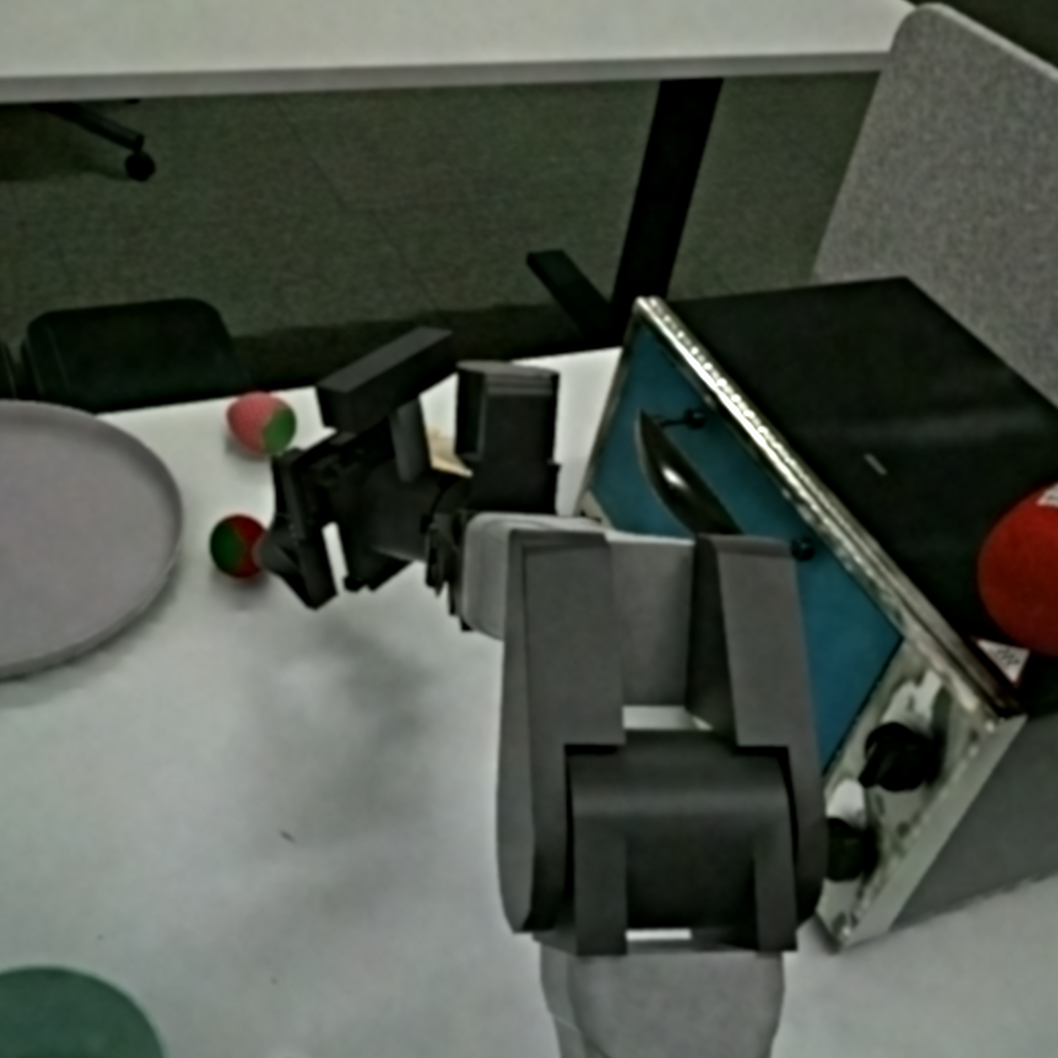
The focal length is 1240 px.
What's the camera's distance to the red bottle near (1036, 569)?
56.6 centimetres.
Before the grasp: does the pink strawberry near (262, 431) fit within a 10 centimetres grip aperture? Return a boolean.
True
